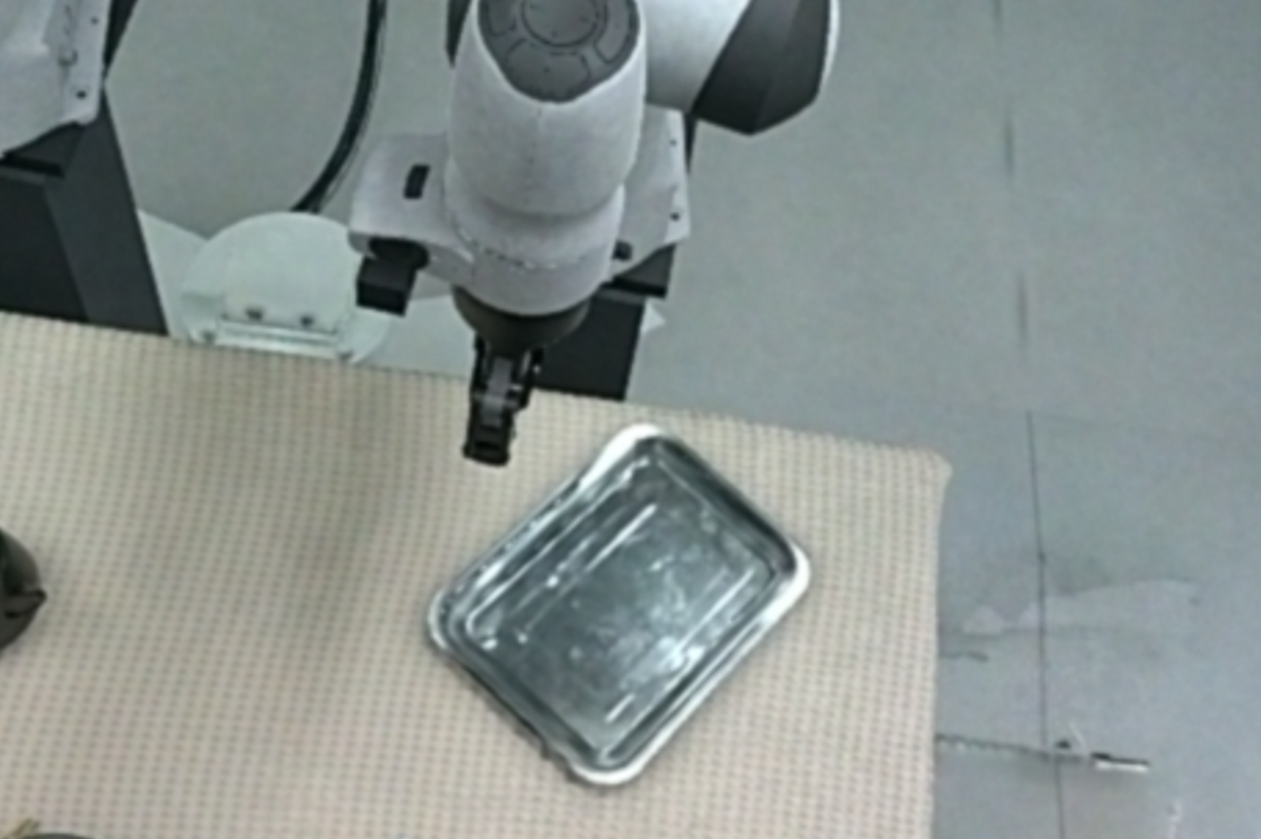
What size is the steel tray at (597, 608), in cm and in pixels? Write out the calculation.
Real size ~ 24.9 cm
Edges: (513, 711), (725, 480)
Size in pixels = sqrt((725 - 513)**2 + (711 - 480)**2) = 314 px
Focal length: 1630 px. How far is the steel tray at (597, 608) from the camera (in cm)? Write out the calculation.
Depth = focal length * real size / size in pixels = 1630 * 24.9 / 314 = 129.3 cm
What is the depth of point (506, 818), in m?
1.161
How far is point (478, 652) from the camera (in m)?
1.207
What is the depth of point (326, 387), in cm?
128.9
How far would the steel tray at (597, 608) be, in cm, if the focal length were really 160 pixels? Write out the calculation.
Depth = focal length * real size / size in pixels = 160 * 24.9 / 314 = 12.7 cm
